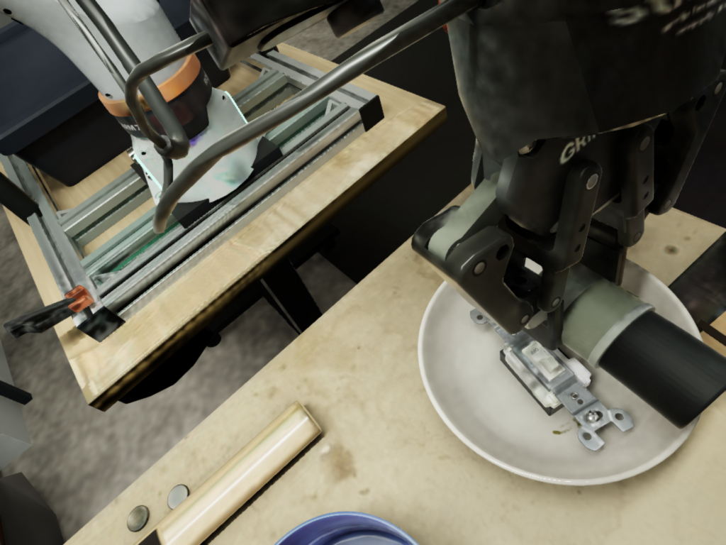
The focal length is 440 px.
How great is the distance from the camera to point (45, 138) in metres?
0.713

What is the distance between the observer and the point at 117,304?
0.556 metres

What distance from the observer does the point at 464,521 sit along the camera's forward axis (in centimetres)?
24.5

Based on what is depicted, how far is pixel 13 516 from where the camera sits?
41.45 inches

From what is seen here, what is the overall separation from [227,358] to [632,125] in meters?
1.507

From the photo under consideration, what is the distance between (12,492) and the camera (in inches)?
43.95

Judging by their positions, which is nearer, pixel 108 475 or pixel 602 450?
pixel 602 450

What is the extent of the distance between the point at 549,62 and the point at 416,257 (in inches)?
10.14

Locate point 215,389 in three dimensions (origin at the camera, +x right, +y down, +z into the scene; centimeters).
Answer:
(-47.9, 37.8, 143.0)

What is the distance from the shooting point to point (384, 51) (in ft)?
0.352

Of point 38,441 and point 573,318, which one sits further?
point 38,441

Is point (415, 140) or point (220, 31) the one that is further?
point (415, 140)

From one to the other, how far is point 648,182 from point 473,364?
156 millimetres

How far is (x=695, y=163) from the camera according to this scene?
148.7 cm

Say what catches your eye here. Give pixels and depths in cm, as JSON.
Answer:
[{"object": "cylindrical container", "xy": [665, 361], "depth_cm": 17.7}, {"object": "light switch", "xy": [564, 381], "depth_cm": 24.7}, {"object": "metal disc", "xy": [141, 512], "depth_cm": 29.5}, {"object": "wooden handled hammer", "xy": [285, 438], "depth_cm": 27.9}]

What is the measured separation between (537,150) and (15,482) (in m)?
1.608

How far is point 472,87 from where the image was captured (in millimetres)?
131

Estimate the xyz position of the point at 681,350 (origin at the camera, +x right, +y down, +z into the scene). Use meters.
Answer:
(0.128, 0.031, 0.177)
